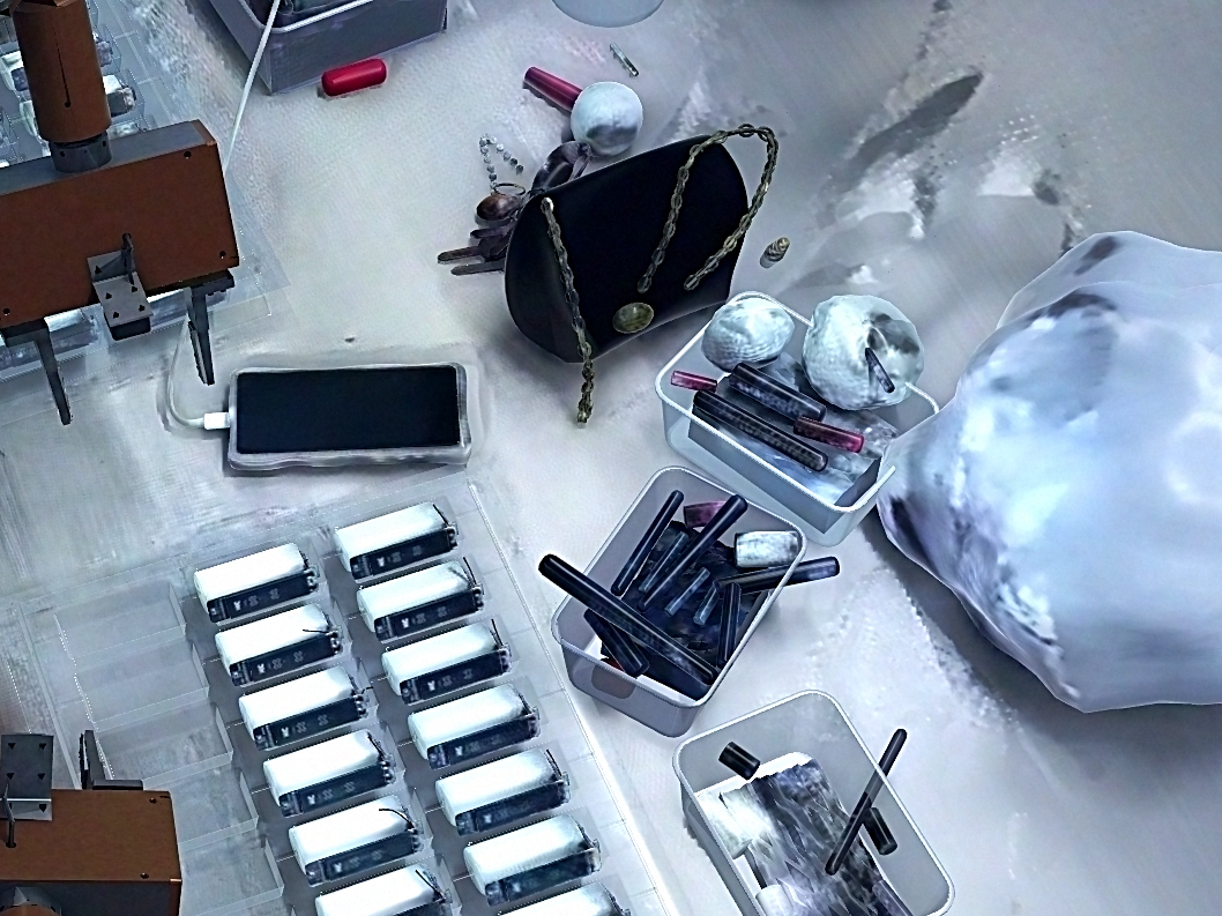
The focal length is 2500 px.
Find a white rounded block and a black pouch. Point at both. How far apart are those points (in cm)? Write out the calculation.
White rounded block: at (250, 573), depth ≈ 159.3 cm
Black pouch: at (579, 299), depth ≈ 163.4 cm
Difference in the image plane ≈ 27.7 cm
Depth difference = 163.4 - 159.3 = 4.1 cm
Total distance = sqrt(difference in the image plane^2 + depth difference^2) = sqrt(27.7^2 + 4.1^2) = 28.0 cm
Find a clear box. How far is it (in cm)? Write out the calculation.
Position in the image: (844, 759)
Edge pixels: (719, 876), (898, 796)
Apparent span = sqrt((898 - 719)^2 + (876 - 796)^2) = 196 px
Real span ≈ 11.7 cm
Depth = focal length * real span / apparent span = 2500 * 11.7 / 196 = 149.2 cm
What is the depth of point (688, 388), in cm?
166.2
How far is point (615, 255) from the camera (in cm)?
166.0
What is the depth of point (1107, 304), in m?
1.58
